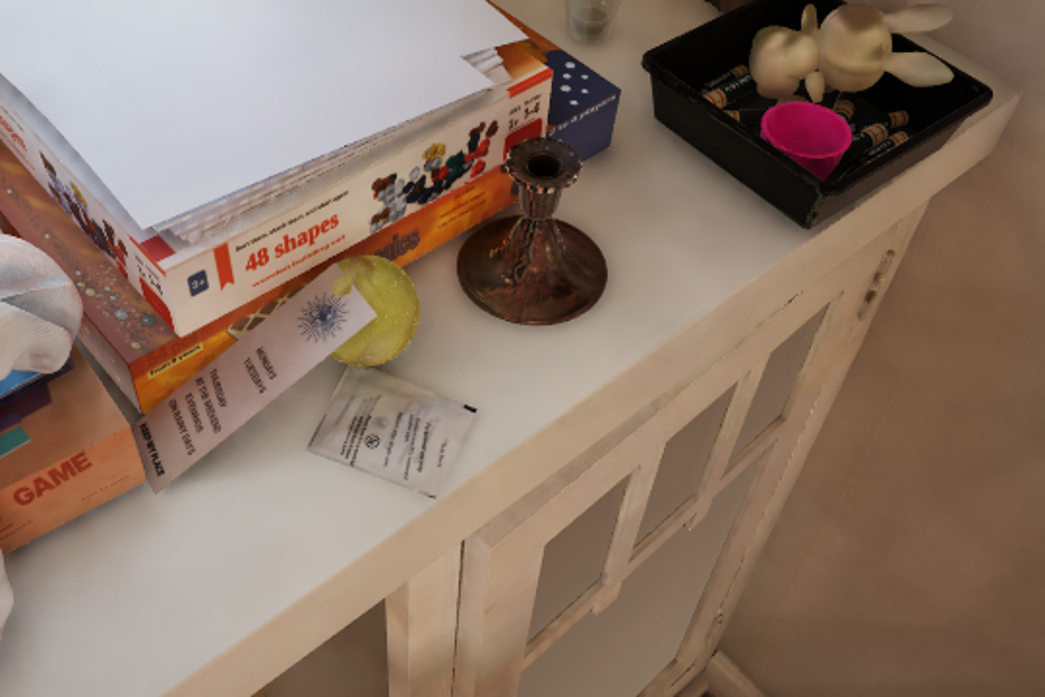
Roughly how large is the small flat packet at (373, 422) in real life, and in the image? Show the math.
Real span ~ 7.8 cm
Edges: (327, 404), (454, 454)
Span in the image = sqrt((454 - 327)**2 + (454 - 404)**2) = 136 px
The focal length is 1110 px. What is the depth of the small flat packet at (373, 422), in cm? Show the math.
Depth = focal length * real span / span in the image = 1110 * 7.8 / 136 = 63.7 cm
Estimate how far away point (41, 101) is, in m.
0.609
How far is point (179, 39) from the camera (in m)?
0.644
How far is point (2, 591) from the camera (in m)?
0.510
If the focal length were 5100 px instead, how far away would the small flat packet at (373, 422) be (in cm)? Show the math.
Depth = focal length * real span / span in the image = 5100 * 7.8 / 136 = 292.5 cm
